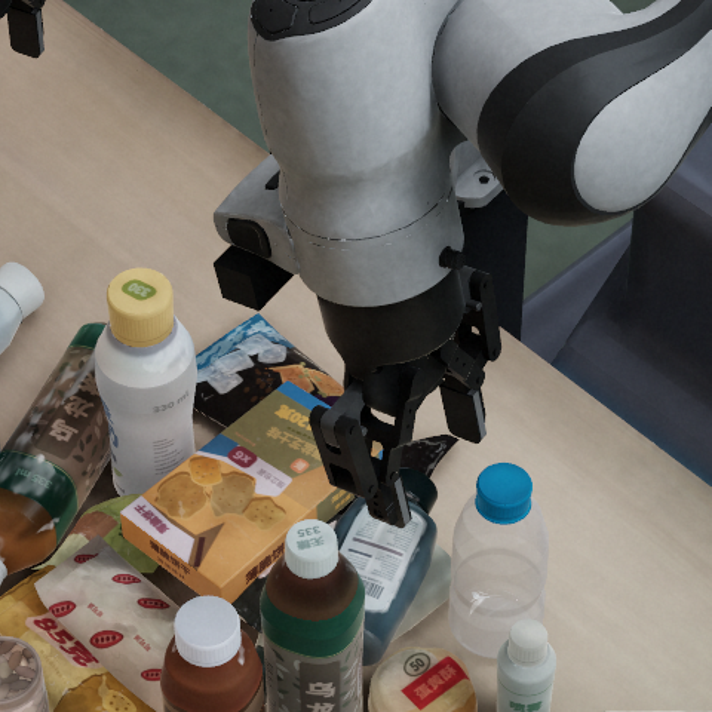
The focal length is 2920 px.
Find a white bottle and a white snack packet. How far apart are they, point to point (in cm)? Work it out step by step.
White bottle: at (141, 387), depth: about 188.2 cm
White snack packet: at (94, 598), depth: about 188.9 cm
Gap in the image plane: about 14.0 cm
Depth gap = 188.9 - 188.2 = 0.7 cm
Distance = sqrt(gap in the image plane^2 + depth gap^2) = sqrt(14.0^2 + 0.7^2) = 14.0 cm
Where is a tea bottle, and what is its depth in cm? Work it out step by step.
Location: (321, 654)
Edges: (262, 631), (363, 631)
Size in pixels = 363 - 262 = 101 px
Real size: about 6.1 cm
Distance from the camera = focal length * real size / size in pixels = 2920 * 6.1 / 101 = 176.4 cm
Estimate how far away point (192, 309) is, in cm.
211.2
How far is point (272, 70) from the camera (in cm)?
140.3
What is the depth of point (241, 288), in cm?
153.8
